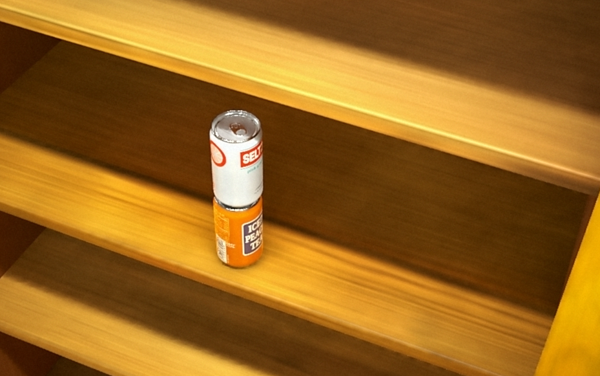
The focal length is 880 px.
the seltzer can seen at (235, 162) distance from viewpoint: 96.8cm
camera-to-pixel (20, 235) distance: 150.2cm
distant one of pixel (466, 240), pixel (182, 332): Pixel (182, 332)
depth of pixel (400, 6): 96.0cm
measured distance pixel (458, 294) to pixel (182, 332): 51.9cm
measured depth of pixel (241, 256): 107.6cm
